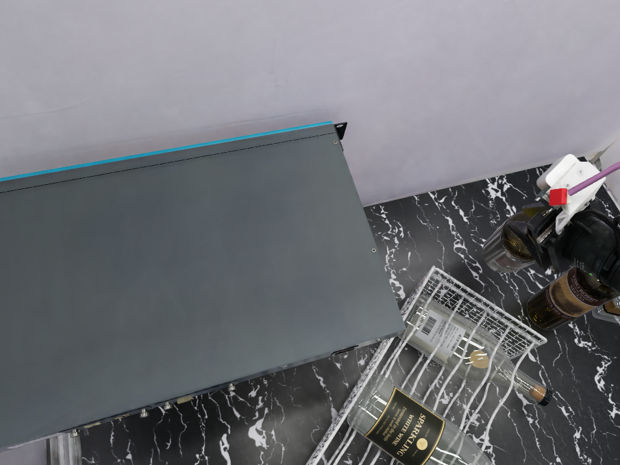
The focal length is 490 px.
Along the viewing direction, how far away is the dark grey network switch at <134, 251> (millimetres)?
Answer:
Depth: 557 millimeters.
Along the viewing direction, how far away is the white wire rack at <411, 300> (millimetres)?
Answer:
Depth: 812 millimeters.
Along the viewing direction, how far away is the surface at <70, 120> (millimetres)?
Answer:
Depth: 569 millimeters.
Along the viewing direction, how far away is the surface at <110, 292> (millimetres)?
Answer:
Depth: 537 millimeters.
Along the viewing direction, how far away is the surface at <9, 268> (millimetres)?
Answer:
Depth: 535 millimeters.
Along the viewing direction, how far away is the surface at <394, 349> (millimetres)?
Answer:
Depth: 852 millimeters.
Would you say the surface at <54, 325> lies more than 790 millimeters from where the camera is? Return a boolean.
Answer:
False
So how far away from us is the surface at <212, 93> in this picture (millimetres)?
Answer:
The depth is 587 millimeters.
